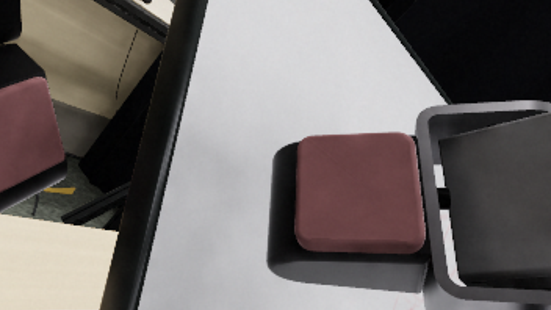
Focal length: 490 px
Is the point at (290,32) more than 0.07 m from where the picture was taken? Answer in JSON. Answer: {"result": true}
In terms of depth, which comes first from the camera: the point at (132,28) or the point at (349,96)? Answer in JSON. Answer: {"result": "point at (349,96)"}
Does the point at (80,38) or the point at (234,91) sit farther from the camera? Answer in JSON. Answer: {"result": "point at (80,38)"}
